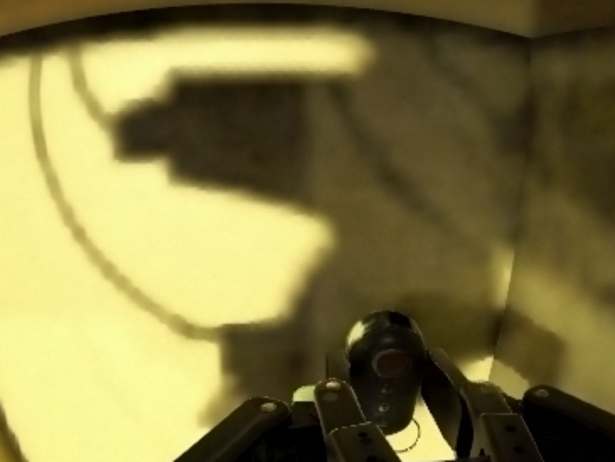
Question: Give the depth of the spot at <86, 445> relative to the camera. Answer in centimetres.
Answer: Approximately 17.6 cm.

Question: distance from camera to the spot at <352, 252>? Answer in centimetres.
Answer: Approximately 16.6 cm.

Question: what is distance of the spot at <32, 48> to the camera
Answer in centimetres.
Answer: Approximately 12.6 cm.

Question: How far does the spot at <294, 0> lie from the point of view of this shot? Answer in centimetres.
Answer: Approximately 13.4 cm.

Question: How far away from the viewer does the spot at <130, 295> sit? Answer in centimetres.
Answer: Approximately 15.8 cm.

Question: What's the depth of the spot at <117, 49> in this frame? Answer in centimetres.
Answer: Approximately 13.2 cm.

